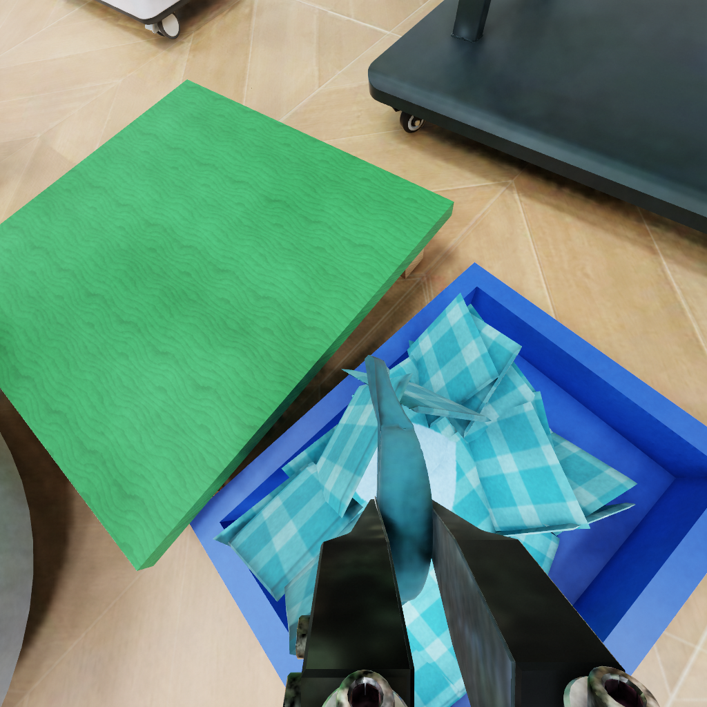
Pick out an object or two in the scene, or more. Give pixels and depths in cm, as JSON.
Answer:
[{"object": "board", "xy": [121, 255], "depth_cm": 40.4}]

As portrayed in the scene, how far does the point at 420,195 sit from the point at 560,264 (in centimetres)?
20.3

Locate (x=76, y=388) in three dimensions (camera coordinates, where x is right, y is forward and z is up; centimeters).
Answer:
(-27.8, 34.2, -3.5)

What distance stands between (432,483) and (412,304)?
0.743 ft

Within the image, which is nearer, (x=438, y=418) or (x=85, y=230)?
(x=438, y=418)

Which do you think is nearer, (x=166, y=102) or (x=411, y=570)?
(x=411, y=570)

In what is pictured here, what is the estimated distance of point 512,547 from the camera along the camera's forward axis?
0.062 metres

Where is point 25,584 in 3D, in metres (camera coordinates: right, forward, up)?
(-0.278, 0.289, -0.196)

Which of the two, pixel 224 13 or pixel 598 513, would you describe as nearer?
pixel 598 513

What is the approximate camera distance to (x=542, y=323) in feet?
1.097

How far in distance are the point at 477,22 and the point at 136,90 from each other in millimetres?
665

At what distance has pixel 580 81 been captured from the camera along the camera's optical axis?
1.384 ft

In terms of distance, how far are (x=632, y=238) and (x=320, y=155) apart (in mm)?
407

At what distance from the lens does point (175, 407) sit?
0.321 m

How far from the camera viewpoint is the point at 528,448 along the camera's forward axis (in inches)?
10.19

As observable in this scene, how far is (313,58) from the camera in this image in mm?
666

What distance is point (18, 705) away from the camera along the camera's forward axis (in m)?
0.323

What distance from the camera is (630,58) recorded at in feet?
1.396
